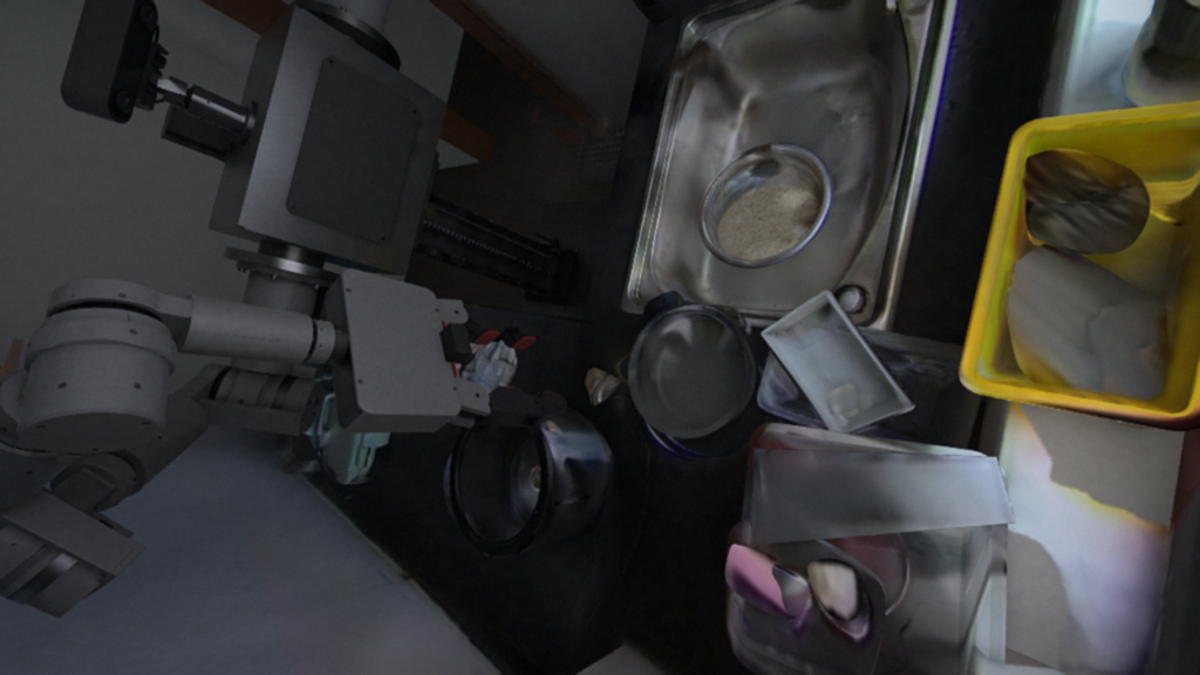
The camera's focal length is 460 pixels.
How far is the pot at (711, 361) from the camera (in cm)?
65.4
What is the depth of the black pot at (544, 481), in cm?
78.3
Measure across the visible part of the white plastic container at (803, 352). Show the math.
True size ~ 15.3 cm
Opposite edges: (795, 309), (876, 425)
Apparent size = sqrt((876 - 795)**2 + (425 - 309)**2) = 141 px
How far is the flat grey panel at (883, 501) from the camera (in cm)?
37.0
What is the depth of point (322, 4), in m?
0.68
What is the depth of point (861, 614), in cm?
38.3
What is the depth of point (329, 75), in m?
0.67
